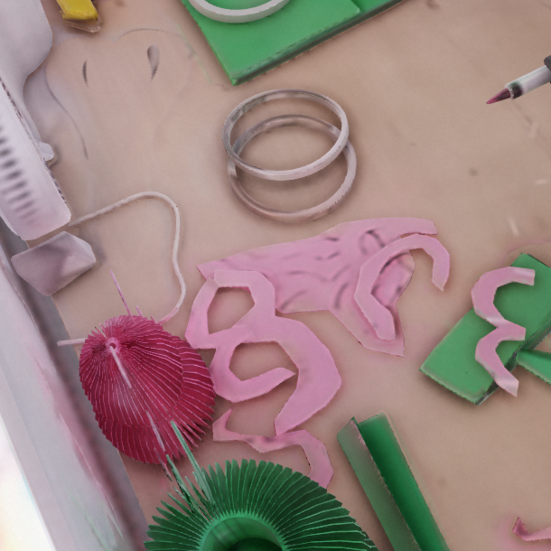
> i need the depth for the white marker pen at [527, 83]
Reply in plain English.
I'd estimate 533mm.
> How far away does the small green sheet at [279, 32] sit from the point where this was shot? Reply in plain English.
724mm from the camera.
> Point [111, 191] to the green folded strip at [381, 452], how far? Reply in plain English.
My estimate is 259mm.
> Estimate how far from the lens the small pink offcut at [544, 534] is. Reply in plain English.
The small pink offcut at [544, 534] sits about 540mm away.
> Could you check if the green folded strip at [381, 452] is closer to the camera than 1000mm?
Yes
